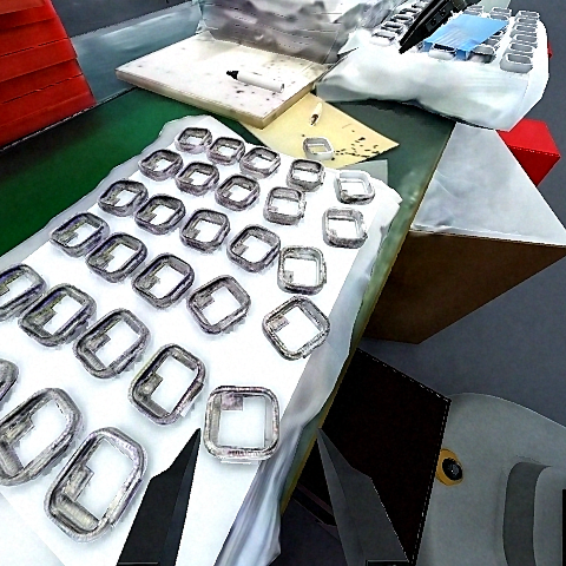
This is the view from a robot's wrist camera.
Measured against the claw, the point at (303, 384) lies right.
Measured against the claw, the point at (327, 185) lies right.
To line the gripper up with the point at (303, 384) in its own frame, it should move 3.5 cm right and 1.2 cm down.
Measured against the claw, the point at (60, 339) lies left.
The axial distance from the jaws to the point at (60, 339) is 6.9 cm.
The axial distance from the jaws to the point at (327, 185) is 21.7 cm.
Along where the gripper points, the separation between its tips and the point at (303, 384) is 5.5 cm.
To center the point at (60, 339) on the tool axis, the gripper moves 15.4 cm left and 2.0 cm up.
